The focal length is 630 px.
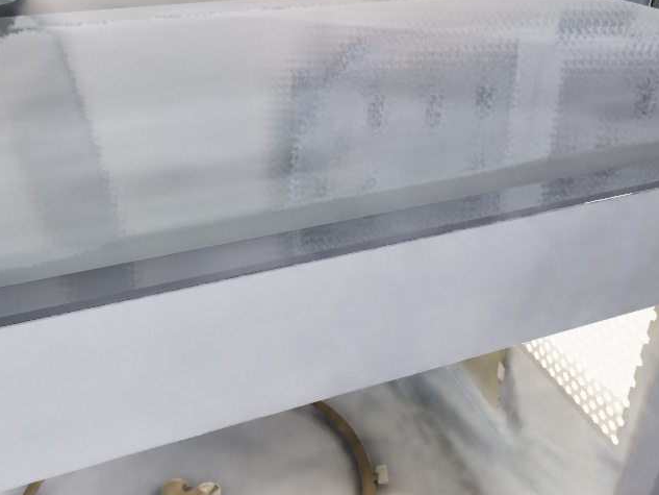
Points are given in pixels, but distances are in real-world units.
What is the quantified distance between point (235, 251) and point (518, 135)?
80 millimetres

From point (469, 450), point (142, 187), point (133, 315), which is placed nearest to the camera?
point (133, 315)

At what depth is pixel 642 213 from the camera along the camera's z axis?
0.446 feet

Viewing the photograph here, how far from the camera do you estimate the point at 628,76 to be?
19.5 cm

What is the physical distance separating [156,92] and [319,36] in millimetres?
82

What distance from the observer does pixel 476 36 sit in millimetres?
245

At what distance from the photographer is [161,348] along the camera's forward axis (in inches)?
4.48

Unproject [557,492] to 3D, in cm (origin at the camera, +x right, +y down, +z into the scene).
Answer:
(8.9, 9.6, 23.4)

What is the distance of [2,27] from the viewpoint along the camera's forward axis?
0.291 metres

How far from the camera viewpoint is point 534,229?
12.8cm

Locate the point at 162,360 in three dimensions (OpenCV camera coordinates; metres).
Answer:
(-0.030, 0.020, 0.115)

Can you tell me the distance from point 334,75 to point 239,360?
116mm

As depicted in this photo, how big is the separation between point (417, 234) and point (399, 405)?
0.878 ft

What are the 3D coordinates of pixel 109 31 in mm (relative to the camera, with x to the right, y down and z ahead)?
(-88, -87, 269)

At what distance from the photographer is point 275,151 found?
0.498ft

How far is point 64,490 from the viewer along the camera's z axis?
0.334 m

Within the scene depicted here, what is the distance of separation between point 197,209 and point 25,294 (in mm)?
34

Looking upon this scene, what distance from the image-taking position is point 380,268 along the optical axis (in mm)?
120

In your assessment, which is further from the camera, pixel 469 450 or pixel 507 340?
pixel 469 450

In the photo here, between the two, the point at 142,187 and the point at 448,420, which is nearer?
the point at 142,187

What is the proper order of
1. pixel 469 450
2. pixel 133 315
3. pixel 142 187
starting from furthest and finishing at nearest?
pixel 469 450 → pixel 142 187 → pixel 133 315

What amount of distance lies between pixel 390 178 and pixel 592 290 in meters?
0.056

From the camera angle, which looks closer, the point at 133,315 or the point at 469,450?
the point at 133,315
